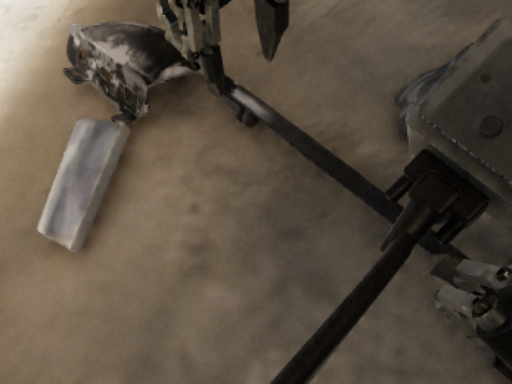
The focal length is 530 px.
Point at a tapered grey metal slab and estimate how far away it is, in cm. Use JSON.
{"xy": [74, 223], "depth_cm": 46.4}
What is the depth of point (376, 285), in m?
0.126
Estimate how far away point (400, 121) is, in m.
0.404
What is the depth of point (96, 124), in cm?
51.3
